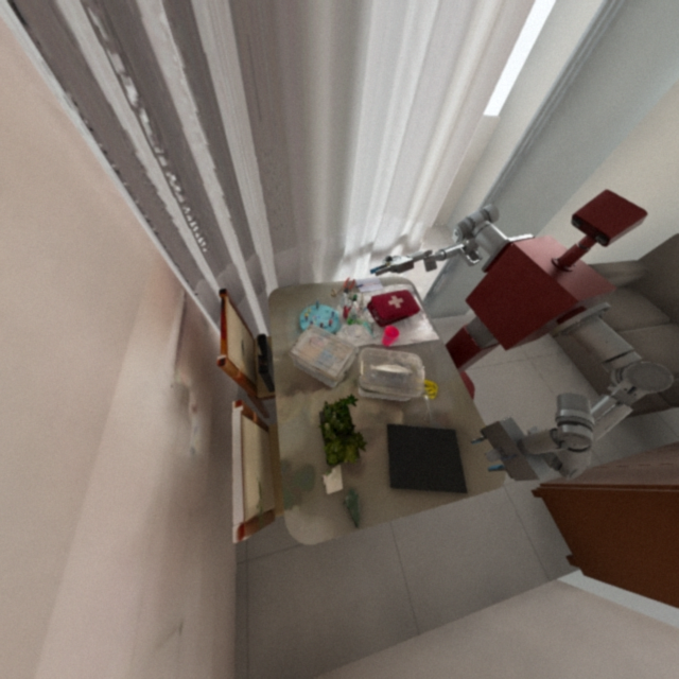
**How far does the camera sit from pixel (264, 378)? Report lengths in millimetres.**
1034

**camera to the green plant at (338, 413) distance pls
Report lengths in millimetres.**
831

**Please compute the straight-line distance between pixel (347, 599) and the green plant at (338, 413). Report lengths in millimetres.**
1111

**Compared with the black slab at (420, 466), is pixel (521, 413) farther from the camera? Return a boolean.**
true

